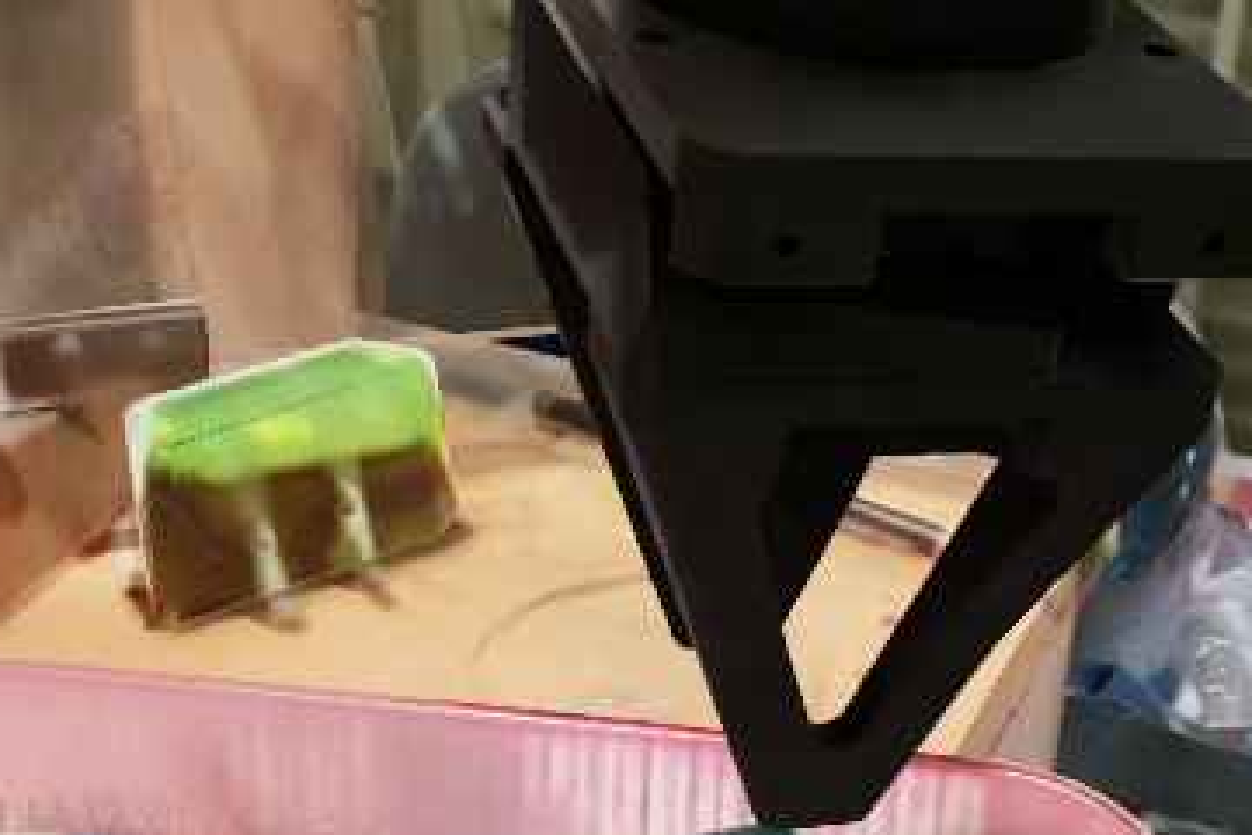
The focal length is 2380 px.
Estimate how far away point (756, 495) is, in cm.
25.1
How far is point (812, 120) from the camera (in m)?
0.227
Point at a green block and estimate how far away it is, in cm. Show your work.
Location: (311, 464)
Edges: (136, 519), (444, 429)
Span in the image = sqrt((444 - 136)**2 + (519 - 429)**2) = 321 px
Real span ~ 6.8 cm
Depth = focal length * real span / span in the image = 2380 * 6.8 / 321 = 50.4 cm
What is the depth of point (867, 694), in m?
0.292
